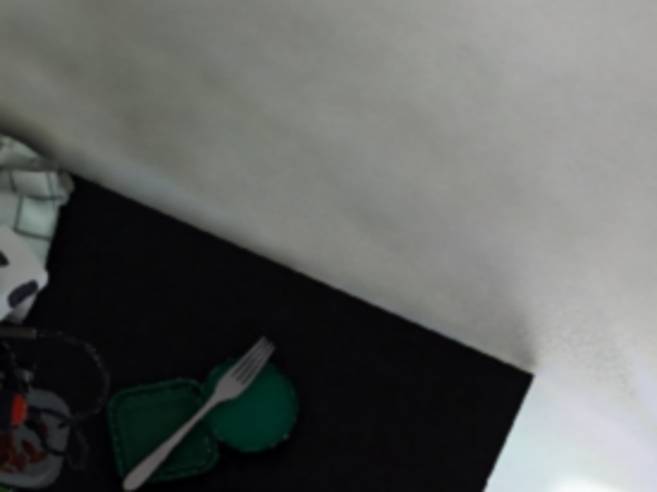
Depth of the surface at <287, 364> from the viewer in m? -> 3.34 metres, roughly.
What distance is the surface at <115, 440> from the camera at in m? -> Approximately 3.30 metres.
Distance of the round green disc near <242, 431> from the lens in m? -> It's roughly 3.30 metres from the lens.
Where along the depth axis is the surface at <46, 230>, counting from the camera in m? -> Looks like 3.34 metres.
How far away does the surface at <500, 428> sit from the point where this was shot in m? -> It's about 3.34 metres away.
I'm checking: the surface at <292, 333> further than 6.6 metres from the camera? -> no
